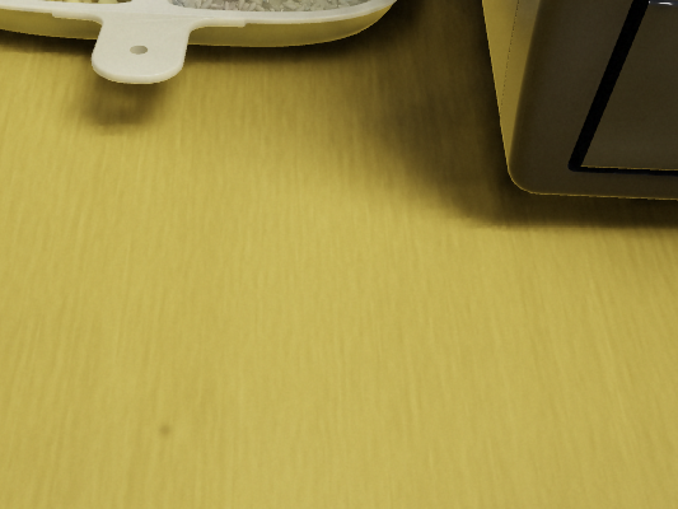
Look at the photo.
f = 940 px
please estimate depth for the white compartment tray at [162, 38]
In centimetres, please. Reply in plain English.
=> The white compartment tray at [162, 38] appears at a camera distance of 25.1 centimetres.
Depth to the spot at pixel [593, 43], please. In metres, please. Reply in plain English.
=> Looking through the camera, the spot at pixel [593, 43] is about 0.194 metres away.
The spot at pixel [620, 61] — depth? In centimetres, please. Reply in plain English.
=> Measured from the camera, the spot at pixel [620, 61] is 20.0 centimetres away.
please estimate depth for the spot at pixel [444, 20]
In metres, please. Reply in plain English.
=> The distance from the camera to the spot at pixel [444, 20] is 0.303 metres.
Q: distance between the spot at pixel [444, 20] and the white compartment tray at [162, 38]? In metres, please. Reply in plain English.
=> In the real scene, the spot at pixel [444, 20] and the white compartment tray at [162, 38] are separated by 0.098 metres, point to point.
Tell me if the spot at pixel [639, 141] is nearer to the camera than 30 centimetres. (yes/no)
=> yes
